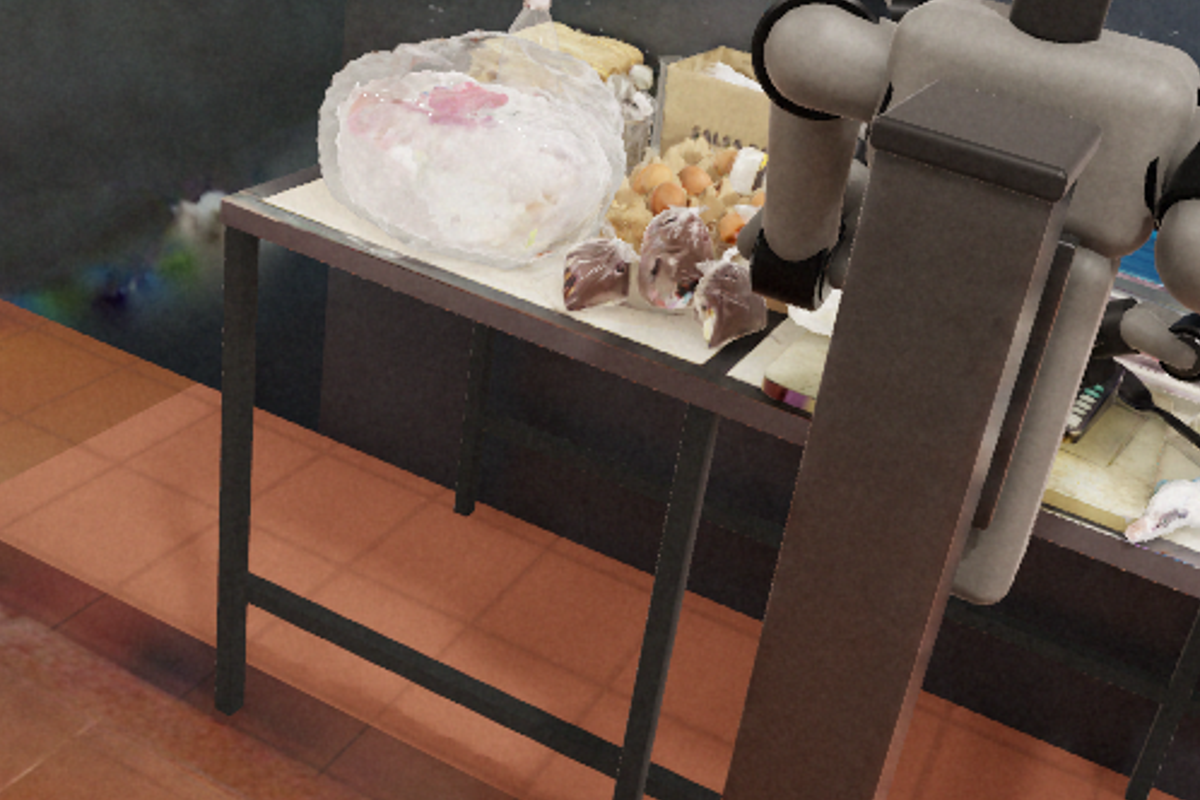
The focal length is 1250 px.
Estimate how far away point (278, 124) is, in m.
2.267
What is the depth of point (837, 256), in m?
1.112
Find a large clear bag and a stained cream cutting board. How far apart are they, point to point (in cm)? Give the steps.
Large clear bag: at (437, 181), depth ≈ 138.1 cm
Stained cream cutting board: at (1075, 485), depth ≈ 118.9 cm
Gap in the image plane ≈ 71.8 cm
Depth gap = 138.1 − 118.9 = 19.2 cm
Total distance = √(gap in the image plane² + depth gap²) = √(71.8² + 19.2²) = 74.3 cm
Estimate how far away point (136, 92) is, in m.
2.377
